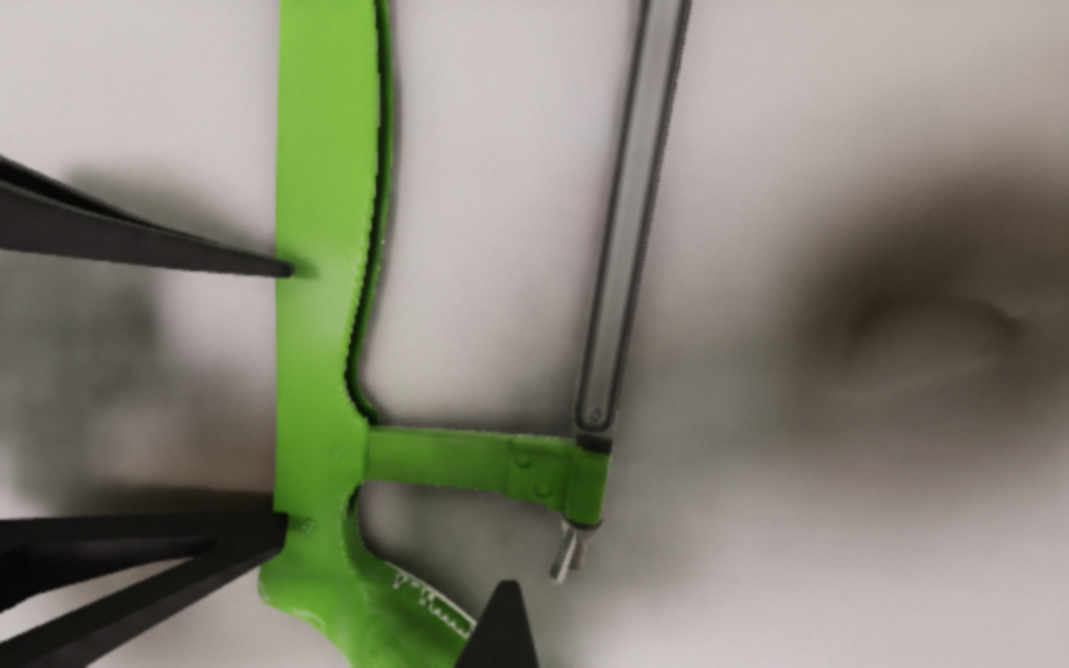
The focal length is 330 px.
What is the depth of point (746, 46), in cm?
9.5
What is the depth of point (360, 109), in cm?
8.7
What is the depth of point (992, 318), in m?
0.10
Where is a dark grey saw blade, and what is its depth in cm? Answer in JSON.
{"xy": [619, 230], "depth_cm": 8.2}
